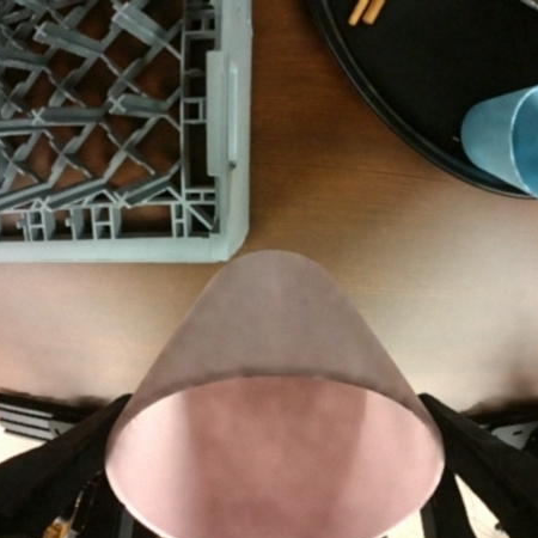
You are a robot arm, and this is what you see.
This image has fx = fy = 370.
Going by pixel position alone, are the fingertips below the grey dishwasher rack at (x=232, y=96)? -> Yes.
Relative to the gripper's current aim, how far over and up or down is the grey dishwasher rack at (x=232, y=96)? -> Left: 2.7 cm, up: 8.9 cm.
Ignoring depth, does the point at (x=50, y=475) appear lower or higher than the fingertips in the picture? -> Lower.
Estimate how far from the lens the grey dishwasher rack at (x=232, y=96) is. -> 19.6 cm.
